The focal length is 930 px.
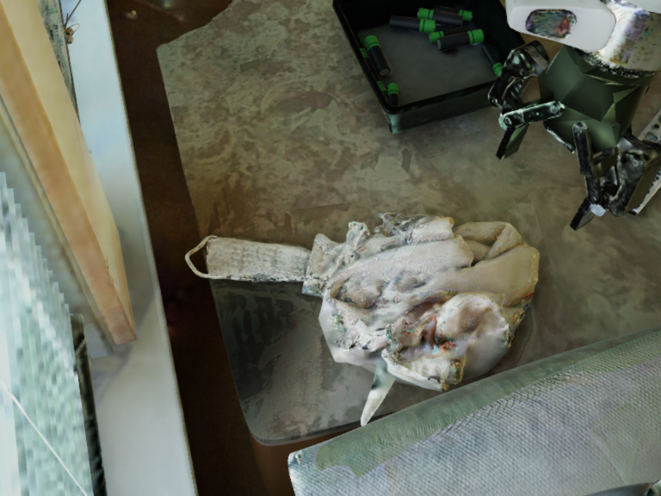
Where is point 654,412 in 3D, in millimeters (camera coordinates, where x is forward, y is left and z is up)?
(658, -229, -116)

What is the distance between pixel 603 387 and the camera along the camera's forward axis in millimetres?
677

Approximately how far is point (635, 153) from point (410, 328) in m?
0.23

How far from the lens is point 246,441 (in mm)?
1400

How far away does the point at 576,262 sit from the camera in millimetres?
892

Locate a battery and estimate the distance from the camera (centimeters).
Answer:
(453,17), 103.0 centimeters

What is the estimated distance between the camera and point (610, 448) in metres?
0.64

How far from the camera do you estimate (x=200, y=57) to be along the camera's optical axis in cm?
103.1

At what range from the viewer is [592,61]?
0.64m

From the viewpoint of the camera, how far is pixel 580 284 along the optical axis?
879 mm

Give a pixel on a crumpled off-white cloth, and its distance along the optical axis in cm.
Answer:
(406, 298), 79.7 cm

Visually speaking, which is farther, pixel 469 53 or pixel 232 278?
pixel 469 53

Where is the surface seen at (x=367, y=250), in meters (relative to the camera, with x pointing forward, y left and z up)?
(0.818, -0.033, -0.002)

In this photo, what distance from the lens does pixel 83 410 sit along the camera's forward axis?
0.76 metres

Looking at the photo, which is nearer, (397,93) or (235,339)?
(235,339)

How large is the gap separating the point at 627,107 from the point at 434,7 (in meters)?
0.43

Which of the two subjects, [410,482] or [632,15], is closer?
[632,15]

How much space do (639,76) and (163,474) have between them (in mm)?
524

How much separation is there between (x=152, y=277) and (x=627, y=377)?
0.48m
